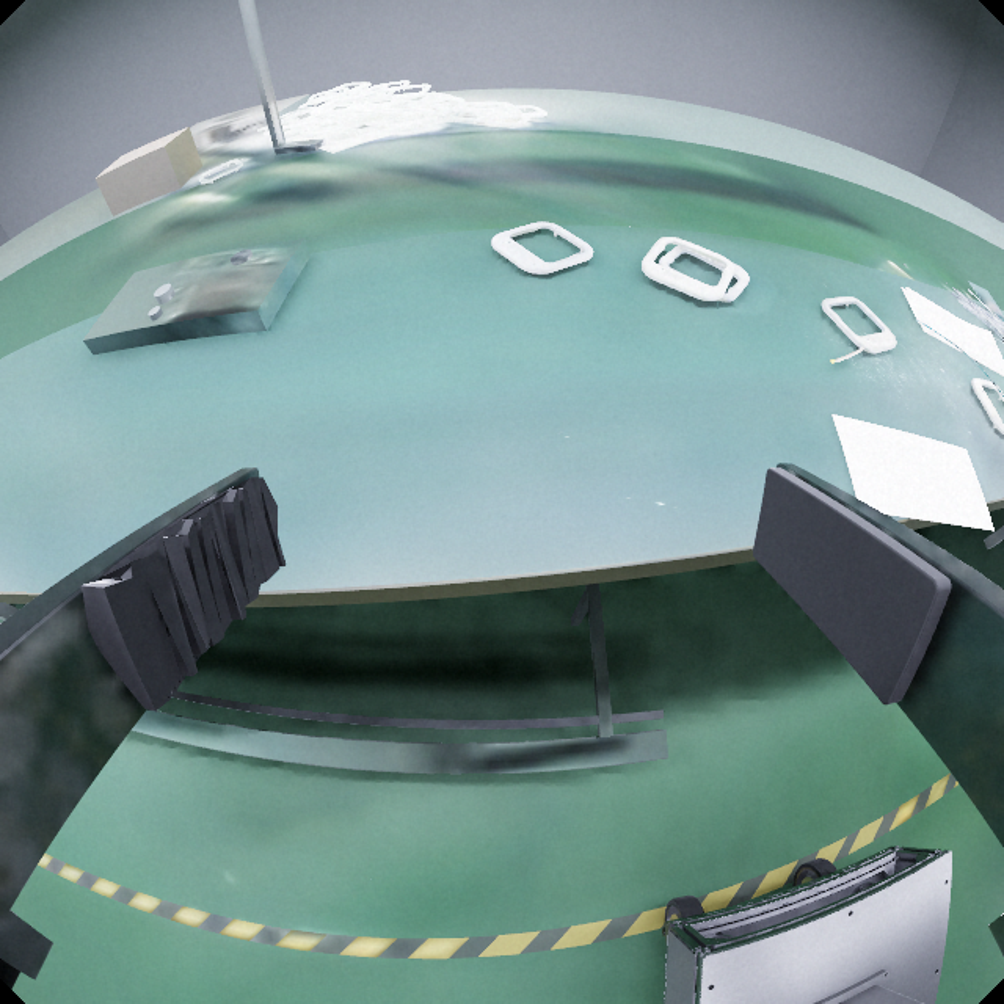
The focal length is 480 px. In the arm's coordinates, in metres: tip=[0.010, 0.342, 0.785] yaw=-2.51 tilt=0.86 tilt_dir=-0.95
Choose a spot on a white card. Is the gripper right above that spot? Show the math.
White card: at (871, 457)
Going straight down, the gripper lands at: (505, 720)
Gap right in the image ≈ 0.328 m
Gap up in the image ≈ 0.160 m
Image right, in the arm's axes = (cos(yaw), sin(yaw)) = (cos(-2.51), sin(-2.51)) = (-0.807, -0.590)
Image up, in the arm's axes = (-sin(yaw), cos(yaw)) = (0.590, -0.807)
Move = gap right × image right + gap up × image up = 0.328 × (-0.807, -0.590) + 0.160 × (0.590, -0.807) = (-0.170, -0.323) m
Target = tip + move = (0.010, 0.342) + (-0.170, -0.323) = (-0.160, 0.019) m
Length of the move = √((-0.170)² + (-0.323)²) = 0.365 m
Lined up (within 0.02 m)? 0.365 ≥ 0.02, so no
